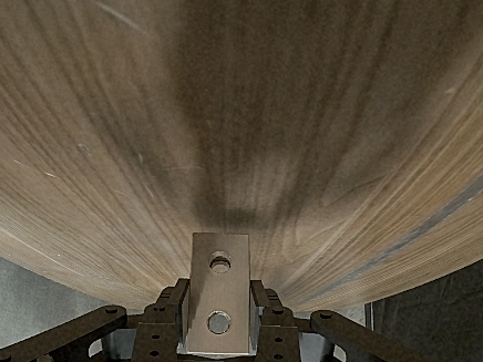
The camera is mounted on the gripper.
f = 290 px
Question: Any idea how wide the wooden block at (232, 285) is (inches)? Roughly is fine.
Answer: approximately 1 inch

